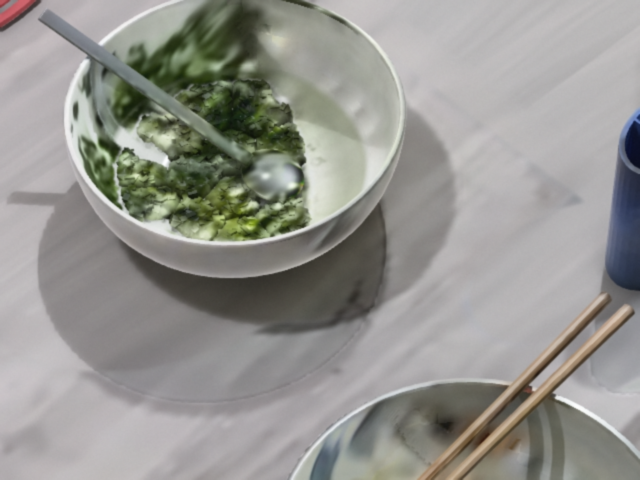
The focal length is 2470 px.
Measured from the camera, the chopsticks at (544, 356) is 1.20 m away.
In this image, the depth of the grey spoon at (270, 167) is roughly 1.35 m.
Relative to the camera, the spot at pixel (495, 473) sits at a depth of 1.22 m.
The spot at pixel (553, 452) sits 1.21 m from the camera.
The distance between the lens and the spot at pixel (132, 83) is 1.34 m.
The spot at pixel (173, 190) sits 1.35 m from the camera.
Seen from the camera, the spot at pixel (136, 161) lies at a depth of 1.35 m.
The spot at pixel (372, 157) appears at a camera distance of 1.35 m.
